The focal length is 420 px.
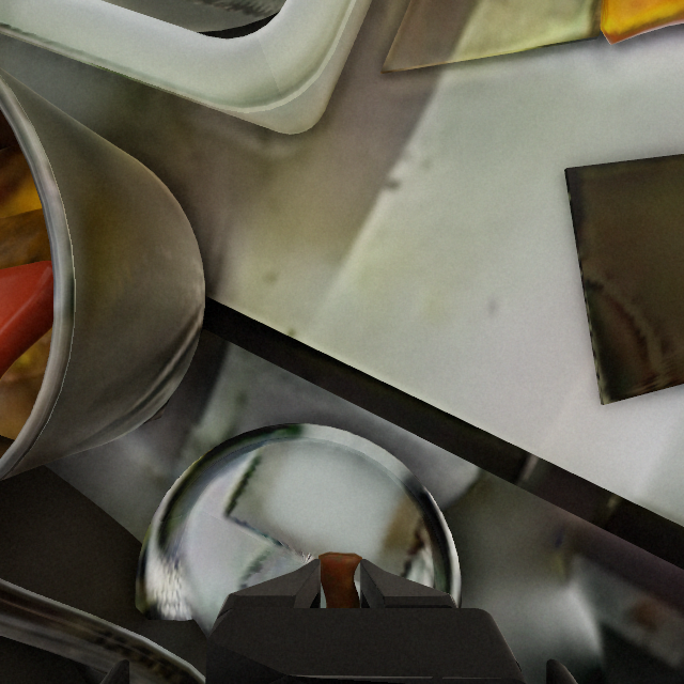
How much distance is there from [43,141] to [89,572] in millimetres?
184

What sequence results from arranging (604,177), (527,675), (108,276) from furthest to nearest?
(527,675), (604,177), (108,276)

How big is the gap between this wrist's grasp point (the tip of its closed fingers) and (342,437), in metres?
0.058

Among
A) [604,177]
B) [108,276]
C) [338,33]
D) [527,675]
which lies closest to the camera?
[338,33]

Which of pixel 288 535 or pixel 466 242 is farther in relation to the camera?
pixel 288 535

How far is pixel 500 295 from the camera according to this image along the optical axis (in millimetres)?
173

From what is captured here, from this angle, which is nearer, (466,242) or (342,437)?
(466,242)

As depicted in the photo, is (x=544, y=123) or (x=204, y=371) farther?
(x=204, y=371)

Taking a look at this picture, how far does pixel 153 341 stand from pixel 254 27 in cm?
14.2

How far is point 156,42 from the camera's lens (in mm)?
103

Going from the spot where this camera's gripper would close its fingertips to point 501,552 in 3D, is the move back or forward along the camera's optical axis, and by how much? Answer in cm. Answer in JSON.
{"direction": "forward", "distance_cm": 2.5}

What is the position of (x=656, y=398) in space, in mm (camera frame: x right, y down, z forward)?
(126, 22, 166)

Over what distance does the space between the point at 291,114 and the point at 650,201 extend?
14.1 centimetres

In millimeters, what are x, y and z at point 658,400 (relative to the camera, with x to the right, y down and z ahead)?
(127, 23, 166)

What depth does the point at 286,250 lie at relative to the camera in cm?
18.2

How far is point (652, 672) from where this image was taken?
198 millimetres

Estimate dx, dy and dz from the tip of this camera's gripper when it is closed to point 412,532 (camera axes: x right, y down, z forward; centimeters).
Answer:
(3.6, -0.5, 2.8)

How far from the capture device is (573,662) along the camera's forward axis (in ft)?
0.662

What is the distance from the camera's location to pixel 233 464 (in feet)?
0.703

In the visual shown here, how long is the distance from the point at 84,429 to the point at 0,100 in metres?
0.096

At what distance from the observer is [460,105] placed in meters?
0.173

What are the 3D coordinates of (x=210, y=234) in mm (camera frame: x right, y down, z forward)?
(-59, -48, 186)

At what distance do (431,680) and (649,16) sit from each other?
22.0 cm

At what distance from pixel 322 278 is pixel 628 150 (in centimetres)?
13.4

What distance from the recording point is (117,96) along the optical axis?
19.0 centimetres

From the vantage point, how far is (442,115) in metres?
0.174

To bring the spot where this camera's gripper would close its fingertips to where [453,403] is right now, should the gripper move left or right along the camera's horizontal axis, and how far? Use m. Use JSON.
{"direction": "right", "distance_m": 0.048}
